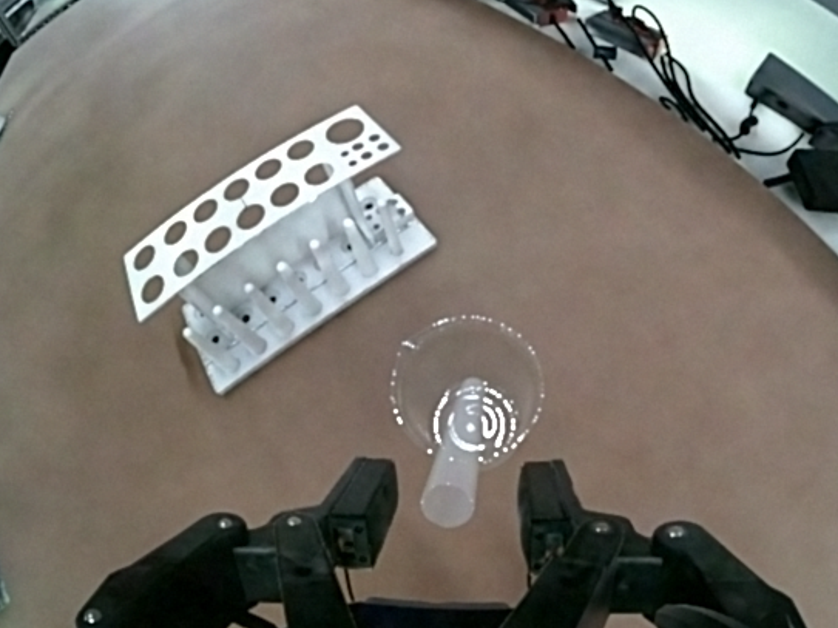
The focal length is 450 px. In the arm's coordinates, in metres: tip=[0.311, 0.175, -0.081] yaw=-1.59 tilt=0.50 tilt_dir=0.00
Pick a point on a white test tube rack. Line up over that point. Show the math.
White test tube rack: pixel (250, 261)
Where the gripper would land: (461, 482)
Offset right in the image ~ -0.179 m
Offset up in the image ~ 0.170 m
Image right, in the arm's axes = (cos(yaw), sin(yaw)) = (cos(-1.59), sin(-1.59)) = (-0.019, -1.000)
Image up, in the arm's axes = (-sin(yaw), cos(yaw)) = (1.000, -0.019)
Move = offset right * image right + offset up * image up = -0.179 * (-0.019, -1.000) + 0.170 * (1.000, -0.019) = (0.173, 0.176) m
New position = tip + move = (0.311, 0.175) + (0.173, 0.176) = (0.484, 0.351) m
Distance to move = sqrt(0.173**2 + 0.176**2) = 0.247 m
Lined up to begin with (within 0.02 m)? 0.247 >= 0.02, so no
